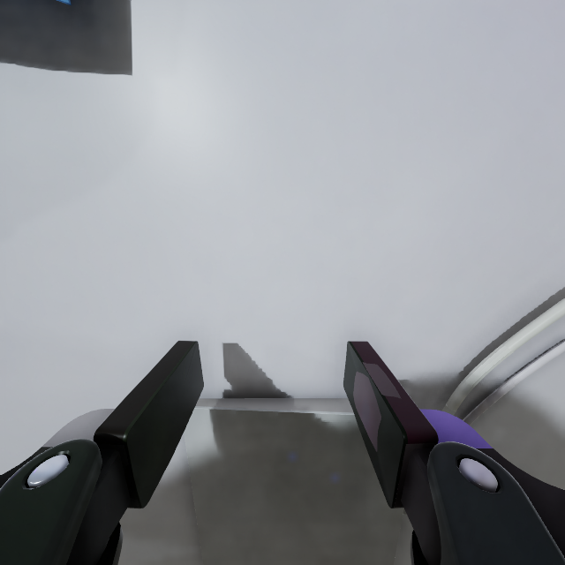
(1) Operator question: is pixel (179, 126) to the gripper's left in this view? Answer in JSON.
Solution: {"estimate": true}
(2) In this wrist-cam shot, is pixel (204, 20) right of the fingers? Answer in JSON.
Solution: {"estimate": false}
(3) How far across, left or right, is pixel (191, 9) from the jaws? (in m) A rough figure will do. Answer in JSON. Count right as positive.
Solution: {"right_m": -0.03}
(4) how far in front of the tool tip is pixel (191, 9), along the approach
(in m) A rough figure will do. Answer in JSON.
Solution: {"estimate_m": 0.02}
